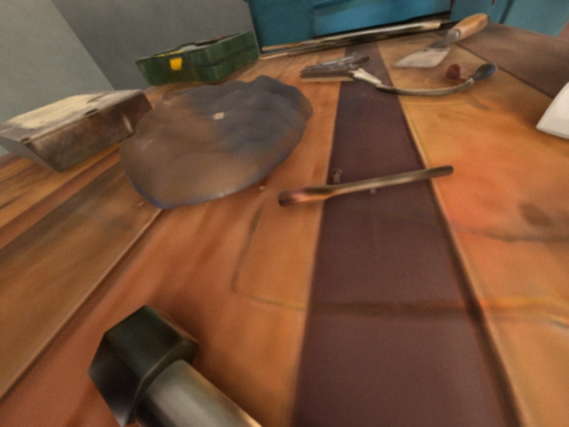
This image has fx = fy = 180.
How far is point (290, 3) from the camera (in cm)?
35.4
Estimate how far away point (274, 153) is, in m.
0.109
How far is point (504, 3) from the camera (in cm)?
30.6
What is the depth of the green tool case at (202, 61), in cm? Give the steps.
Real size ≈ 20.9 cm
Edges: (142, 74), (257, 51)
Size in pixels = √((257 − 142)² + (74 − 51)²) = 117 px
Distance = focal length × real size / size in pixels = 180 × 20.9 / 117 = 32.2 cm
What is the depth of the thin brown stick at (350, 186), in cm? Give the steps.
Real size ≈ 8.5 cm
Edges: (278, 200), (453, 168)
Size in pixels = √((453 − 278)² + (200 − 168)²) = 178 px
Distance = focal length × real size / size in pixels = 180 × 8.5 / 178 = 8.6 cm
